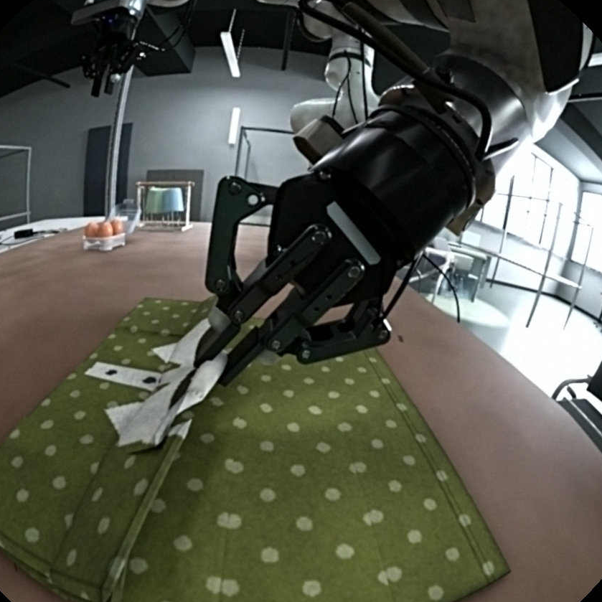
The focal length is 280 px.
Input: Depth to the egg carton located at <125, 210>, please. Give it in cm. Format: JSON
Output: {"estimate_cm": 71.6}
Input: Need the closer of the cup rack located at <153, 184> and the spot at <145, 361> to the camera. Format: JSON
Output: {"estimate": "spot at <145, 361>"}
Input: Calculate the distance from the cup rack located at <153, 184> to the egg carton located at <125, 210>. Give it in cm. Format: JSON
Output: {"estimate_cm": 27.4}
Input: The spot at <336, 301> is how far from the camera (cm)? Format: JSON
Output: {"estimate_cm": 14.4}
Input: Need the closer of the spot at <296, 117> and the spot at <78, 319> to the camera. Format: JSON
Output: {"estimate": "spot at <78, 319>"}
Input: Find the distance between the spot at <57, 298> and the camera. Give it in cm. Format: JSON
Output: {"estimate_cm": 30.5}
Input: How much distance separates the camera from the spot at <500, 173> (cm)? Format: JSON
Output: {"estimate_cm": 10.7}
Input: distance from camera to the spot at <449, 570> (cm)? Format: JSON
Output: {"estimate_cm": 7.9}
